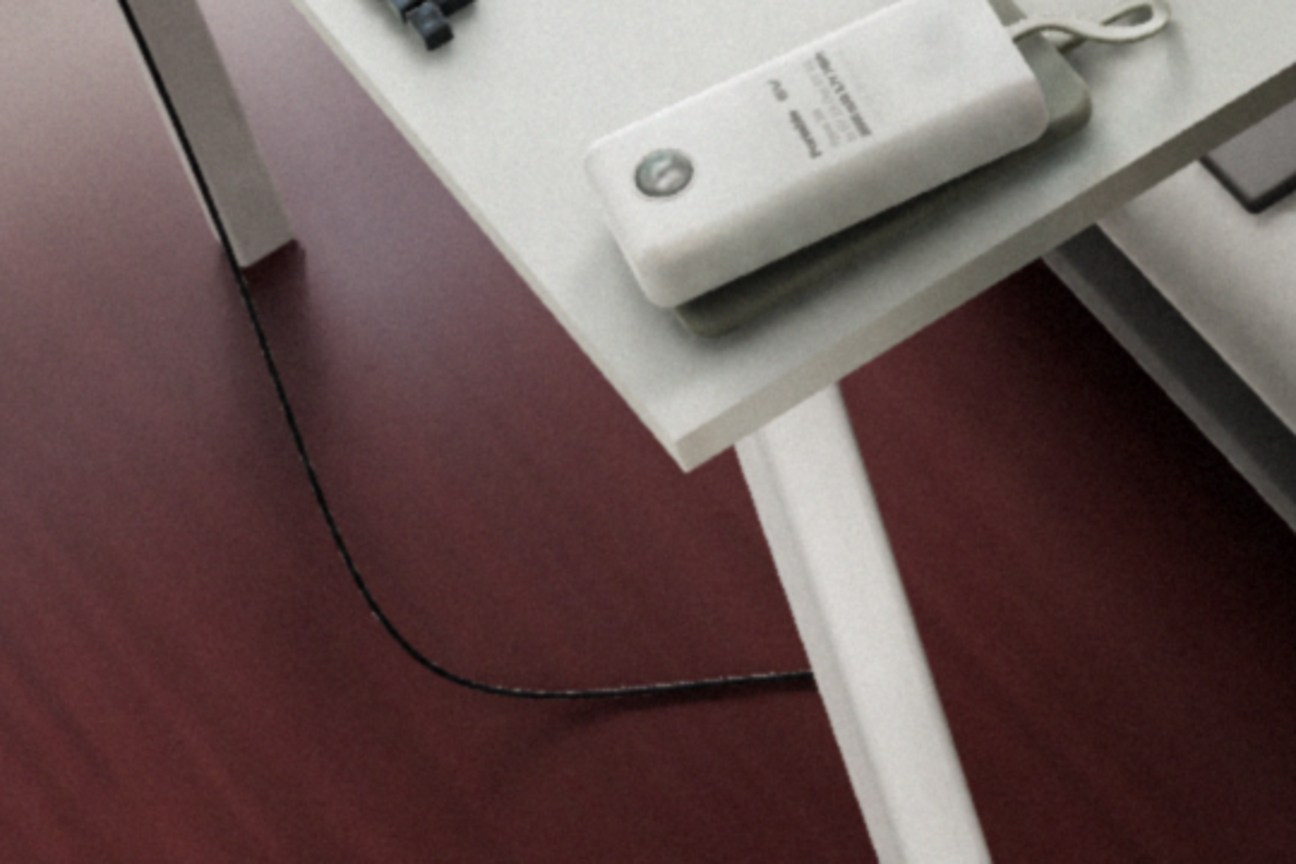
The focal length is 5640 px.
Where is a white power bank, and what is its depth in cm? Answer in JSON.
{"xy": [810, 116], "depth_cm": 190.5}
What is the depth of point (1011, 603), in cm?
272.5
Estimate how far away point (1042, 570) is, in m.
2.733
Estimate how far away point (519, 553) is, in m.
2.806
